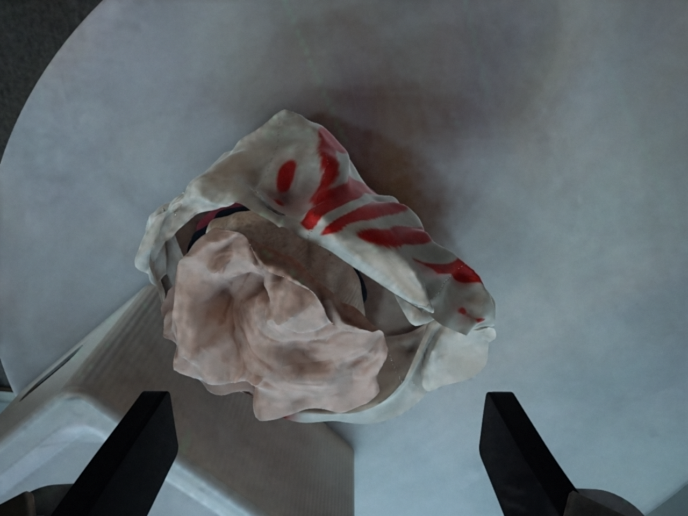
the point at <616, 506>-to-light pink cloth at <223, 323> depth gap	0.239 m.
point-to-point distance the light pink cloth at <223, 323>–the point at <381, 252>	0.143 m.
est. distance the point at <187, 49> to the point at <27, 430>	0.346 m.
measured depth of the point at <27, 430>	0.318 m.
front-most of the point at <381, 252>, the point at <191, 163>	The point at <381, 252>.
